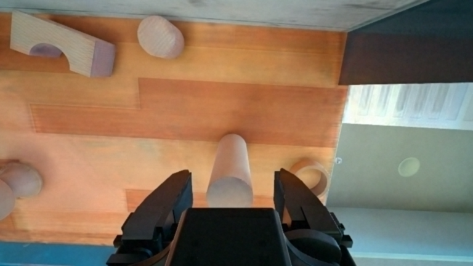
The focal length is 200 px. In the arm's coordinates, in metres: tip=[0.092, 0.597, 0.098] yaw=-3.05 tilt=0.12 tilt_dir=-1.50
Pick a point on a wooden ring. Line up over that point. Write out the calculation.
Wooden ring: pixel (324, 185)
Where the gripper would land: (234, 142)
Error right in the picture: about 0.091 m
Error up in the picture: about -0.043 m
Picture right, in the arm's axes = (cos(yaw), sin(yaw)) = (cos(-3.05), sin(-3.05)) = (-0.996, -0.091)
Picture up, in the arm's axes = (-sin(yaw), cos(yaw)) = (0.091, -0.996)
Move = error right * picture right + error up * picture up = 0.091 * (-0.996, -0.091) + (-0.043) * (0.091, -0.996) = (-0.095, 0.035) m
Target = tip + move = (0.092, 0.597) + (-0.095, 0.035) = (-0.003, 0.632) m
Distance to move = sqrt((-0.095)^2 + 0.035^2) = 0.101 m
Lined up to begin with (within 0.02 m)? 0.101 >= 0.02, so no
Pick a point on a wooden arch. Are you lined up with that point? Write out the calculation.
Wooden arch: pixel (31, 42)
Where the gripper would land: (234, 142)
Error right in the picture: about -0.154 m
Error up in the picture: about 0.090 m
Picture right, in the arm's axes = (cos(yaw), sin(yaw)) = (cos(-3.05), sin(-3.05)) = (-0.996, -0.091)
Picture up, in the arm's axes = (-sin(yaw), cos(yaw)) = (0.091, -0.996)
Move = error right * picture right + error up * picture up = -0.154 * (-0.996, -0.091) + 0.090 * (0.091, -0.996) = (0.162, -0.076) m
Target = tip + move = (0.092, 0.597) + (0.162, -0.076) = (0.254, 0.521) m
Distance to move = sqrt(0.162^2 + (-0.076)^2) = 0.179 m
Lined up (within 0.02 m)? 0.179 >= 0.02, so no
